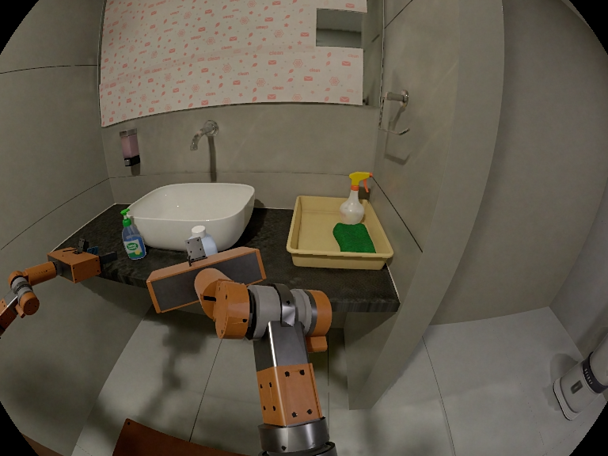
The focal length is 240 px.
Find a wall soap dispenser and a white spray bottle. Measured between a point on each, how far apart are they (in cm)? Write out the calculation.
Wall soap dispenser: pixel (128, 150), depth ≈ 84.2 cm
White spray bottle: pixel (350, 214), depth ≈ 87.1 cm
Difference in the image plane ≈ 99.8 cm
Depth difference = 87.1 − 84.2 = 2.9 cm
Straight-line distance = √(difference in the image plane² + depth difference²) = √(99.8² + 2.9²) = 99.8 cm
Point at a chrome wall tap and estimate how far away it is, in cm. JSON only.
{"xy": [209, 131], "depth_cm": 84.0}
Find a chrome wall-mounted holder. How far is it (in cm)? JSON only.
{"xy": [389, 96], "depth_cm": 53.9}
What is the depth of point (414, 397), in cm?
93.4
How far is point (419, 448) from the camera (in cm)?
67.9
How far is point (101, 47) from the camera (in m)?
0.631
